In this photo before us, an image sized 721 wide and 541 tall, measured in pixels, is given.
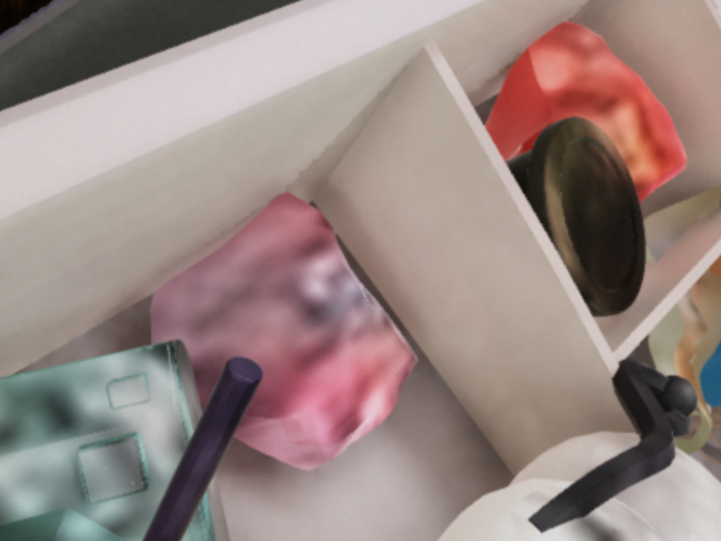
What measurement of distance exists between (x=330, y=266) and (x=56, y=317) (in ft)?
0.112

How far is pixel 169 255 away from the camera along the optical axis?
0.096m

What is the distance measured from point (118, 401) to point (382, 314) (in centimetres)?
4.0

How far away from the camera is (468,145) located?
0.085m

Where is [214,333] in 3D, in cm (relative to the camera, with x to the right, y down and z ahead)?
(-1.9, 0.8, 9.5)

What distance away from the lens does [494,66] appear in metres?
0.119

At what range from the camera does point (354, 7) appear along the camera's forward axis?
0.072m

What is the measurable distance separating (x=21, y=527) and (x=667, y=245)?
10.7 cm

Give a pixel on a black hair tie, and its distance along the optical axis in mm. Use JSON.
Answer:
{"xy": [661, 401], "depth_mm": 87}

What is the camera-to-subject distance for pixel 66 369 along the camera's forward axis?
0.257ft

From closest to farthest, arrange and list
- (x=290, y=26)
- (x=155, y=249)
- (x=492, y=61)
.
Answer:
(x=290, y=26) < (x=155, y=249) < (x=492, y=61)

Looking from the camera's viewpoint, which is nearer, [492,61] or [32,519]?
[32,519]

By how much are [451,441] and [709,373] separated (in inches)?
2.17

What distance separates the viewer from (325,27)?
7.0 cm

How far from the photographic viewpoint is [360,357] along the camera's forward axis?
99 millimetres

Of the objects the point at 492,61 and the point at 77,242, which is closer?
the point at 77,242

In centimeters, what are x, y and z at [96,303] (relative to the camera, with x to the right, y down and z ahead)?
(-3.4, 0.4, 9.4)

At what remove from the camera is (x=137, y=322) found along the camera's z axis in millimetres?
108
